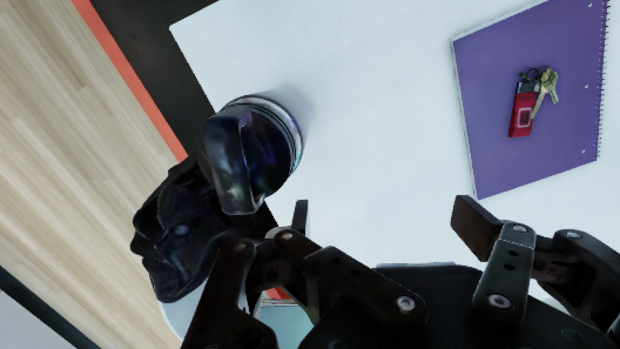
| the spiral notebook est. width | 21.2 centimeters |
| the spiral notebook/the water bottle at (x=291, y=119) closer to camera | the water bottle |
